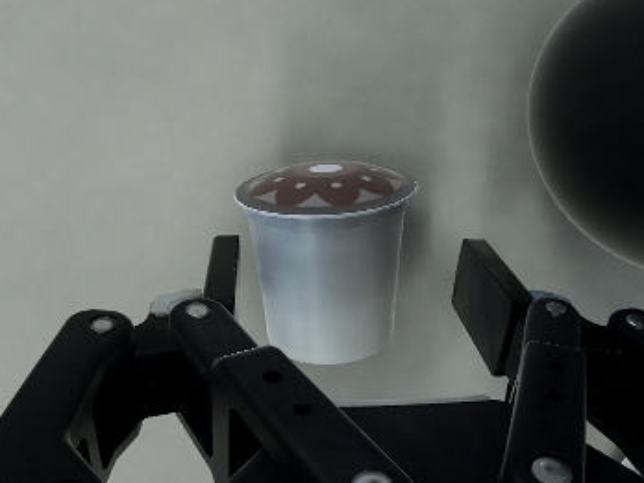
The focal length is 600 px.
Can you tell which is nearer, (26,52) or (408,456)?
(408,456)

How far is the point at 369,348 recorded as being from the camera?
0.162 meters

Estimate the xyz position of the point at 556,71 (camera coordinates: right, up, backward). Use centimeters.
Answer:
(6.2, 4.4, -14.6)

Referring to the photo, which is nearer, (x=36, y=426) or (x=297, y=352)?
(x=36, y=426)

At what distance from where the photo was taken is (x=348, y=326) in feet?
0.512

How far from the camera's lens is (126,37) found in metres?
0.174

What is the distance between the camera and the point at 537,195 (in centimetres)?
20.0

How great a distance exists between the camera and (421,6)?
0.184 metres

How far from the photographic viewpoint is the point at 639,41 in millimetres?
114

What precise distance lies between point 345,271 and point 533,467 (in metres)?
0.080

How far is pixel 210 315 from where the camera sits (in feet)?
0.377

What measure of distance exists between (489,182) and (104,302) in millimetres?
134

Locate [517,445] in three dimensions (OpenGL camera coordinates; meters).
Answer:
(0.029, -0.029, -0.081)

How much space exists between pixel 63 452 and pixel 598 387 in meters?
0.111

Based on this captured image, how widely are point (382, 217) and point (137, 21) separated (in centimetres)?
9.9

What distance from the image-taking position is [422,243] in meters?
0.198

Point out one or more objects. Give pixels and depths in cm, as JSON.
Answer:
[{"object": "small white cup", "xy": [334, 300], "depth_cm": 15.2}]
